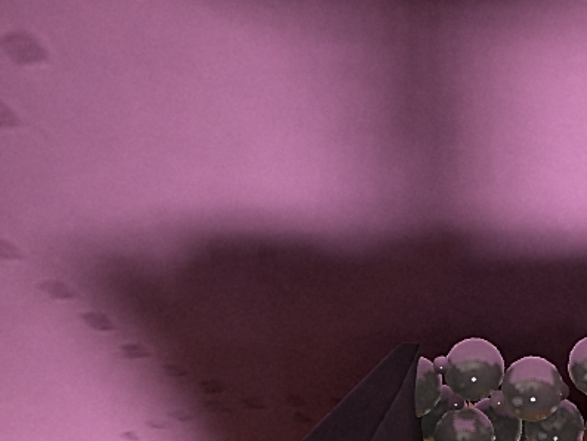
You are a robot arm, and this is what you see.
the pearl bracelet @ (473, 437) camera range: 99 mm.
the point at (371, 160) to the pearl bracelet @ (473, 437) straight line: 39 mm.
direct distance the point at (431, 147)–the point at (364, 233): 18 mm.
